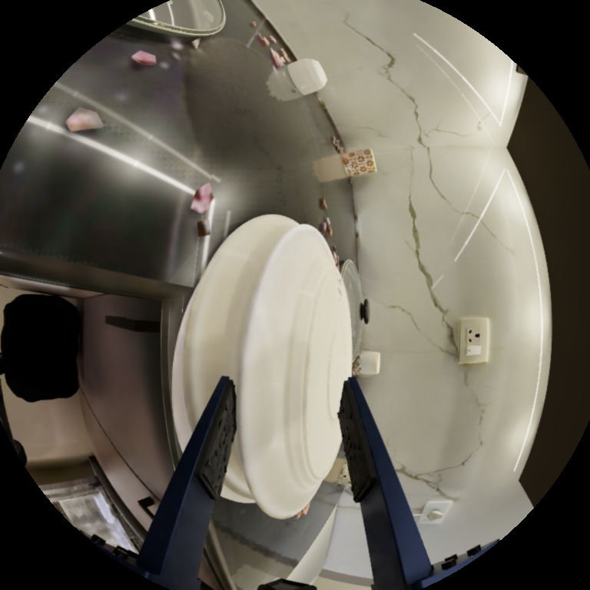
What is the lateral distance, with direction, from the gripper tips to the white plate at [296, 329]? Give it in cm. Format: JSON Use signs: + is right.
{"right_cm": 0.4}
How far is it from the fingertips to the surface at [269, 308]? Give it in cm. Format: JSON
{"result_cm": 4.8}
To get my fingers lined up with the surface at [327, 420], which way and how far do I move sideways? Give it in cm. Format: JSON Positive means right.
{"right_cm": 3.2}
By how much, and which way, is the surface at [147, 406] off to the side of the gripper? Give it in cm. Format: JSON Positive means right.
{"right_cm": -15.9}
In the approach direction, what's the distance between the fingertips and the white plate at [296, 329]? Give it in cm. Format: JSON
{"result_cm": 3.9}
